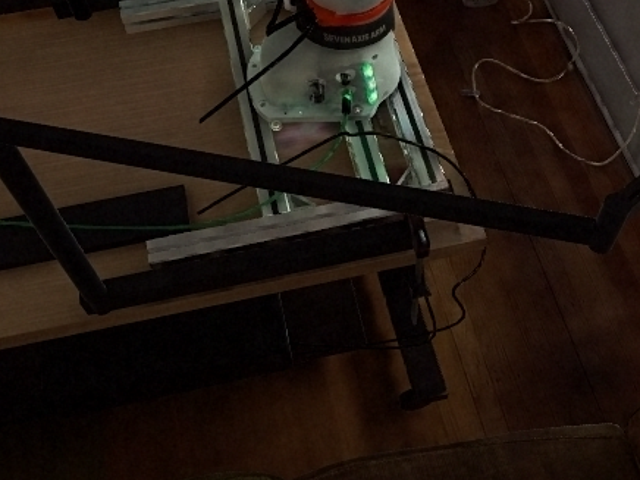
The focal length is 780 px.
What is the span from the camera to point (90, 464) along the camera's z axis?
1650 mm

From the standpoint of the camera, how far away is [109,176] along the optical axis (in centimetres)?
115.3

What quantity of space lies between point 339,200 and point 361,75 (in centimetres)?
43.9

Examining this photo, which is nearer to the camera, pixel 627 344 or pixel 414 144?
pixel 414 144

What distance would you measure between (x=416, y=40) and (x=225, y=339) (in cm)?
115.5

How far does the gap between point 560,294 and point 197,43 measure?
1025 millimetres

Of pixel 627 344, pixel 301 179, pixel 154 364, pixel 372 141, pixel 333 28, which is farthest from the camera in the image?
pixel 627 344

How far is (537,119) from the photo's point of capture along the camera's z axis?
208.8 cm

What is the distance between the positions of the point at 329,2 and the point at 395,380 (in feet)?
3.135

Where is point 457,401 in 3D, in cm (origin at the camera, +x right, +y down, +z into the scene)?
(30.2, 35.5, 167.7)

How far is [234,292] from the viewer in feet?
3.427

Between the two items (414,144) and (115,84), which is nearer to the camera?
(414,144)

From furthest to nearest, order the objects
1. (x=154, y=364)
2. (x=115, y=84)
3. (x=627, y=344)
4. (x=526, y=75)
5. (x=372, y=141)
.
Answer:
(x=526, y=75) → (x=627, y=344) → (x=154, y=364) → (x=115, y=84) → (x=372, y=141)

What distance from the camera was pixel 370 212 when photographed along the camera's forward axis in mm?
1046

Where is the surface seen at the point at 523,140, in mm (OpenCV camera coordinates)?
(544, -267, 2053)

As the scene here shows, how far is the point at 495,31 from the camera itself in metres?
2.271

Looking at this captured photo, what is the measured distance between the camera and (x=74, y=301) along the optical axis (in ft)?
3.430

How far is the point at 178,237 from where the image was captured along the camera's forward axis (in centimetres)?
104.3

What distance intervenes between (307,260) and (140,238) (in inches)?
9.32

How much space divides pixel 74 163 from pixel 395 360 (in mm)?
865

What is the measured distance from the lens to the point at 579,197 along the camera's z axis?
194.6 centimetres

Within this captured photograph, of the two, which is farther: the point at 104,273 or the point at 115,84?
the point at 115,84

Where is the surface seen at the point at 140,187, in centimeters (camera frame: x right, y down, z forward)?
(-25.7, -7.5, 114.0)
